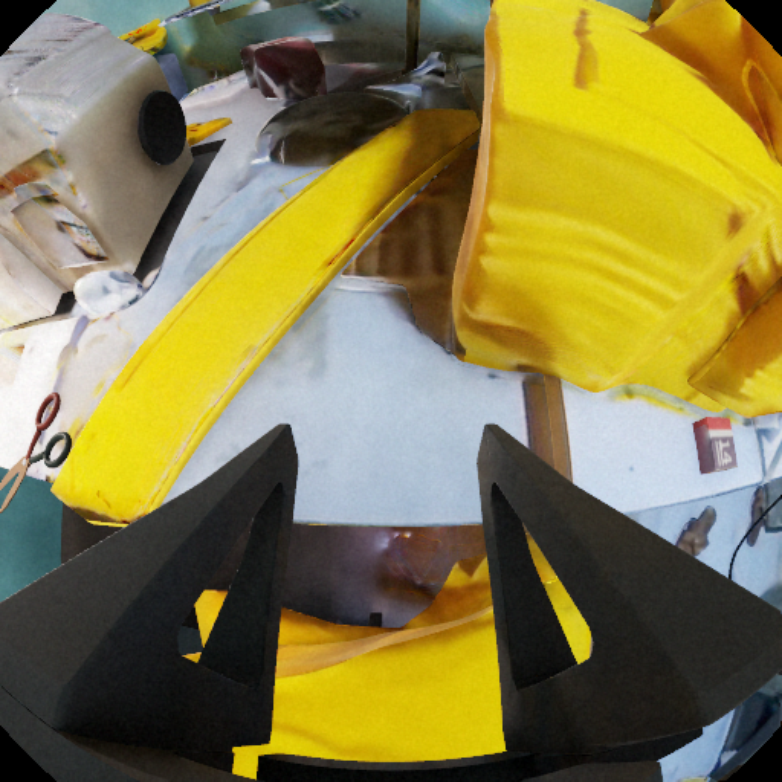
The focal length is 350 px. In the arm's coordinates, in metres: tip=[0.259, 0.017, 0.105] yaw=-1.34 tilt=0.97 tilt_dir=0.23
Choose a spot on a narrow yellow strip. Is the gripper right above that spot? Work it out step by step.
Narrow yellow strip: pixel (180, 365)
Where the gripper would land: (388, 473)
Error right in the picture: about -0.107 m
Error up in the picture: about 0.049 m
Picture right, in the arm's axes = (cos(yaw), sin(yaw)) = (cos(-1.34), sin(-1.34)) = (0.229, -0.973)
Picture up, in the arm's axes = (-sin(yaw), cos(yaw)) = (0.973, 0.229)
Move = error right * picture right + error up * picture up = -0.107 * (0.229, -0.973) + 0.049 * (0.973, 0.229) = (0.023, 0.115) m
Goal = tip + move = (0.259, 0.017) + (0.023, 0.115) = (0.282, 0.132) m
Distance to move = sqrt(0.023^2 + 0.115^2) = 0.117 m
Lined up (within 0.02 m)? 0.117 >= 0.02, so no
